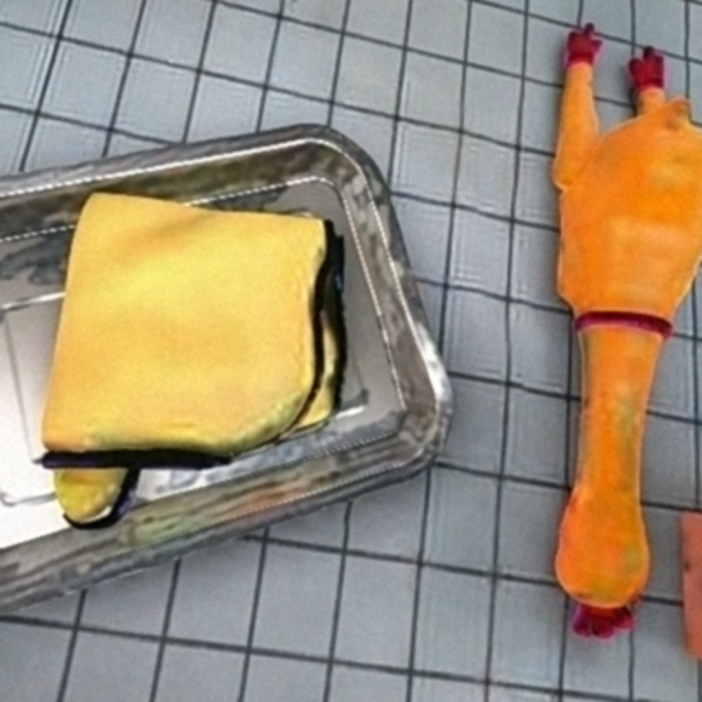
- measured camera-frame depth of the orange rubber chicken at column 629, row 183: 290 mm.
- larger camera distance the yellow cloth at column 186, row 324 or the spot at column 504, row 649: The spot at column 504, row 649.
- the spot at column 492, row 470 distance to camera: 304 mm.
